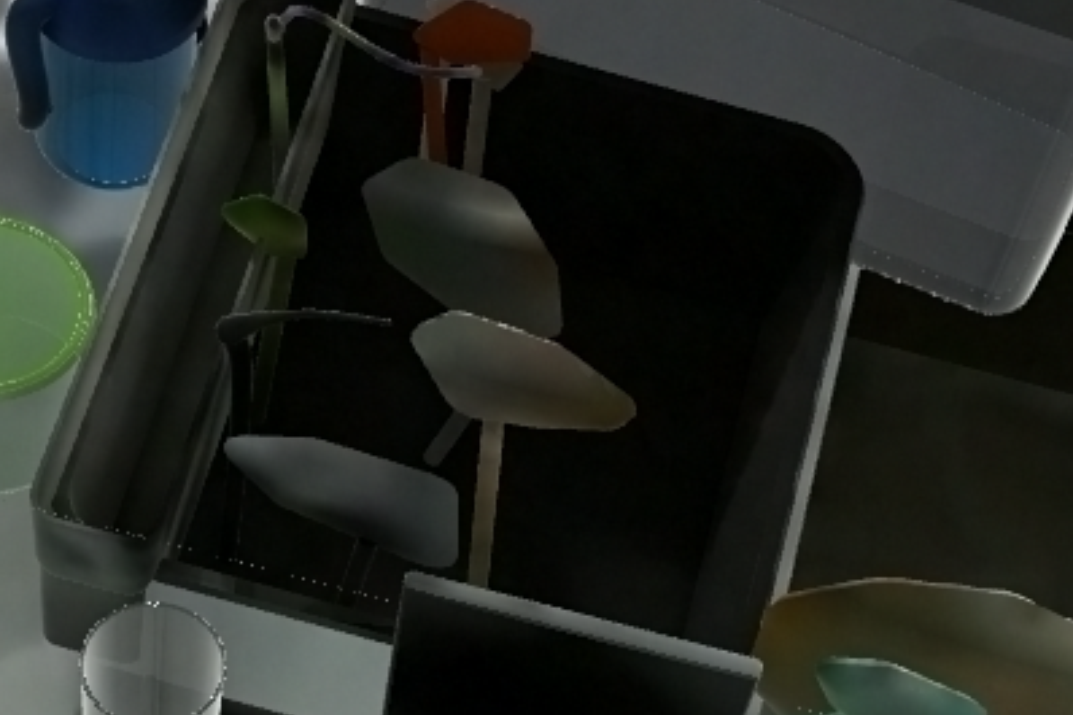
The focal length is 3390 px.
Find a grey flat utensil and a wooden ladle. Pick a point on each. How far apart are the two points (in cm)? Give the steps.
Grey flat utensil: pixel (465, 230), depth ~ 127.2 cm
Wooden ladle: pixel (505, 379), depth ~ 120.1 cm
Difference in the image plane ~ 6.2 cm
Depth difference = 127.2 - 120.1 = 7.1 cm
Straight-line distance = sqrt(difference in the image plane**2 + depth difference**2) = sqrt(6.2**2 + 7.1**2) = 9.4 cm
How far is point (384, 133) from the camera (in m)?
1.448
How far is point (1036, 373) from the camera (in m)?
1.828
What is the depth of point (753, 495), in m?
1.350
